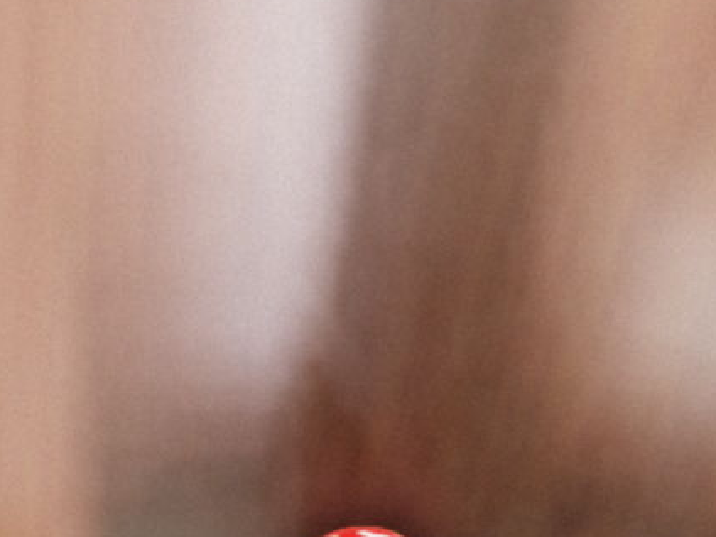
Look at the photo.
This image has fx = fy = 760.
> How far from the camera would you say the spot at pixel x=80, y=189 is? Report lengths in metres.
0.101 m.
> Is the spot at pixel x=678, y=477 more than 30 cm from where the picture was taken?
No.
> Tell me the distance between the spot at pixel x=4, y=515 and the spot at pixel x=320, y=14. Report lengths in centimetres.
8.7 cm.
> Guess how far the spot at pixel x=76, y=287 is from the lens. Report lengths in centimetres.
10.5 cm.
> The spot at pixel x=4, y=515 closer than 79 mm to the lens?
No.
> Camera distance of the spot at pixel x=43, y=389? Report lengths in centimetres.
10.9 cm.
